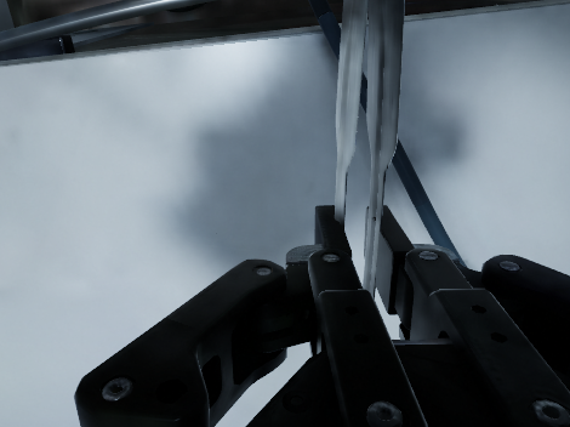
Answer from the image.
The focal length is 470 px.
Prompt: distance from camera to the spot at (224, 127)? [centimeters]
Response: Maybe 25.0 centimeters.

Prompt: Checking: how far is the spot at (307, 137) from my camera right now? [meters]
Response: I'd estimate 0.255 meters.

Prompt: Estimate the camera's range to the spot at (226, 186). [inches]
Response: 10.4 inches from the camera.

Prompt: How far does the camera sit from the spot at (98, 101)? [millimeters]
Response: Estimated at 241 millimeters.

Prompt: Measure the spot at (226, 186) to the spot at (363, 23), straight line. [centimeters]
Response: It's about 16.2 centimeters.

